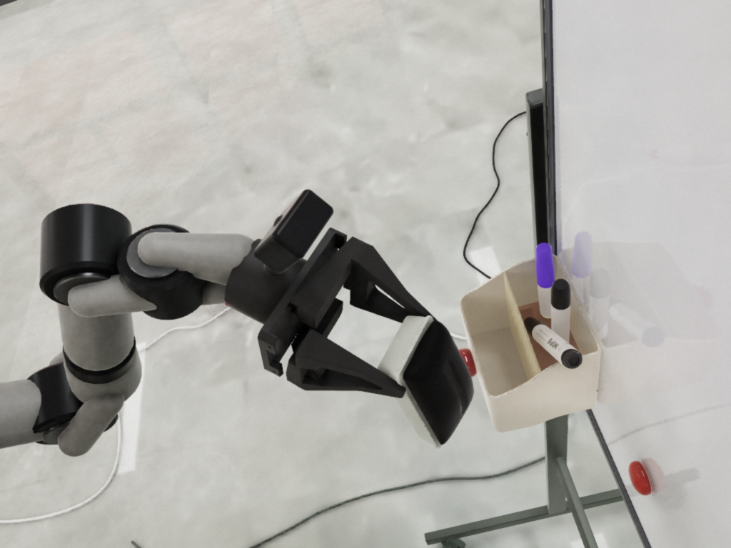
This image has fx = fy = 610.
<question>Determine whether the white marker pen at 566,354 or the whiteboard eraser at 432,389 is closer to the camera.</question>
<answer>The whiteboard eraser</answer>
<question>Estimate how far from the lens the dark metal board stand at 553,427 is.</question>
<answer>0.953m</answer>
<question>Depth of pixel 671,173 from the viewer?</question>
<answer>0.293m</answer>
